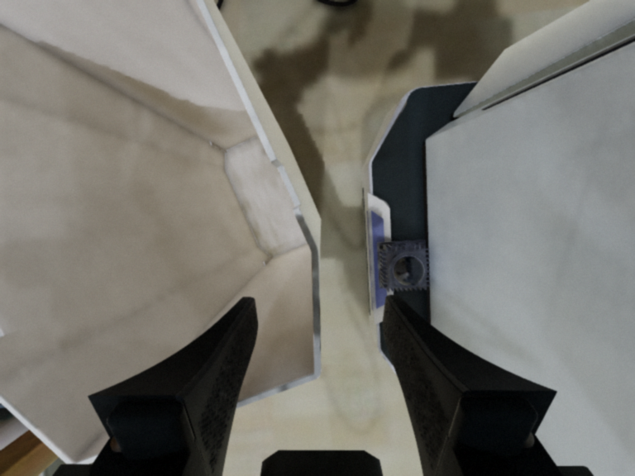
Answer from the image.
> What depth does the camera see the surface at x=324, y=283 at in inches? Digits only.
23.6
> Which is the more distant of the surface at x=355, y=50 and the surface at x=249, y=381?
surface at x=355, y=50
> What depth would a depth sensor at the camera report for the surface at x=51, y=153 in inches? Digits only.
8.4
